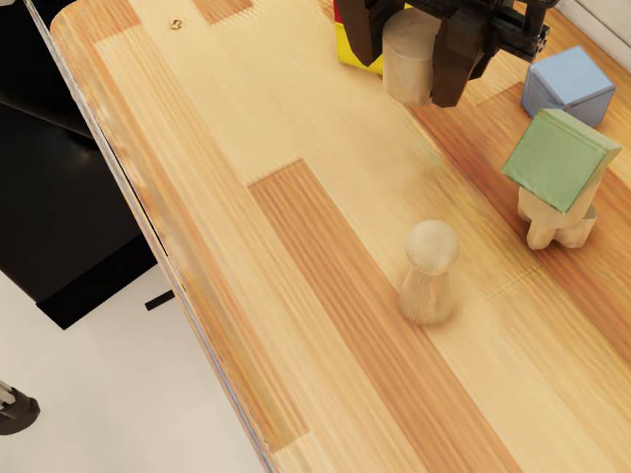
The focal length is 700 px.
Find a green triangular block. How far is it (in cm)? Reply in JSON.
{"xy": [555, 161], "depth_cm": 25.5}
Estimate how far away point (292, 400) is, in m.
0.28
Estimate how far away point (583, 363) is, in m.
0.28
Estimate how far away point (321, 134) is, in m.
0.35
